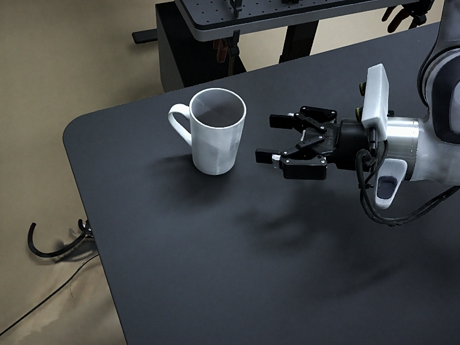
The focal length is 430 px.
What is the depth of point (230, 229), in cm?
66.7
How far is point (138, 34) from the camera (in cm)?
200.0
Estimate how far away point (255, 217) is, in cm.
68.3
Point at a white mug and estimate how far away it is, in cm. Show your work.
Pixel: (215, 136)
Edge pixels: (195, 94), (234, 159)
Apparent size = √((234 - 195)² + (159 - 94)²) = 76 px
True size ≈ 12.3 cm
Depth = focal length × true size / apparent size = 430 × 12.3 / 76 = 69.6 cm
